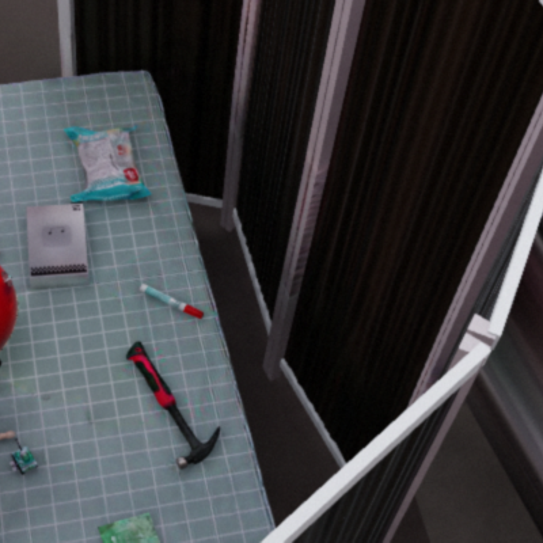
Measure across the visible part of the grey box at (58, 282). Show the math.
True span: about 11.5 cm
Edge pixels: (31, 285), (89, 280)
Span in pixels = sqrt((89 - 31)^2 + (285 - 280)^2) = 58 px
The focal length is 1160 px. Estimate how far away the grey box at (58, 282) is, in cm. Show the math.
Depth = focal length * true span / span in pixels = 1160 * 11.5 / 58 = 230.0 cm
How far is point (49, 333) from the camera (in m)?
2.30
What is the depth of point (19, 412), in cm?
219.5
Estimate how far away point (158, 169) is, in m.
2.55
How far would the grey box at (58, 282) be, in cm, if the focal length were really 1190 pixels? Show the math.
Depth = focal length * true span / span in pixels = 1190 * 11.5 / 58 = 235.9 cm
